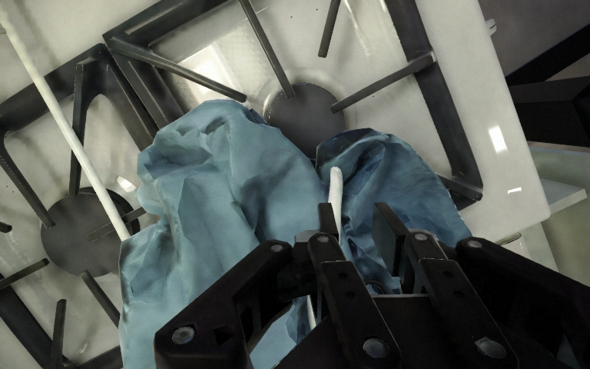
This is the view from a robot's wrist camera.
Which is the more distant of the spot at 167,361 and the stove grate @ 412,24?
the stove grate @ 412,24
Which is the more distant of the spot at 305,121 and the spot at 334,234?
the spot at 305,121
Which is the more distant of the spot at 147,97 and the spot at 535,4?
the spot at 535,4
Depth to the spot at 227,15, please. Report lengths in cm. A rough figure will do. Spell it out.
twenty-six centimetres
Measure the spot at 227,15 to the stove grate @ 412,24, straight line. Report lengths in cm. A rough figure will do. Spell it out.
fifteen centimetres
